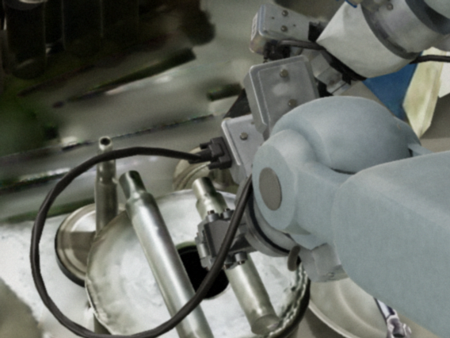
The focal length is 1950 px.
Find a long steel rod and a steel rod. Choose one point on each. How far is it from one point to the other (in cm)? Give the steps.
Long steel rod: at (161, 240), depth ≈ 148.1 cm
Steel rod: at (263, 320), depth ≈ 144.5 cm
Difference in the image plane ≈ 9.7 cm
Depth difference = 148.1 - 144.5 = 3.6 cm
Straight-line distance = sqrt(difference in the image plane^2 + depth difference^2) = sqrt(9.7^2 + 3.6^2) = 10.3 cm
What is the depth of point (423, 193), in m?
1.050
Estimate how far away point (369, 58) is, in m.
1.655
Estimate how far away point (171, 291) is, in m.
1.453
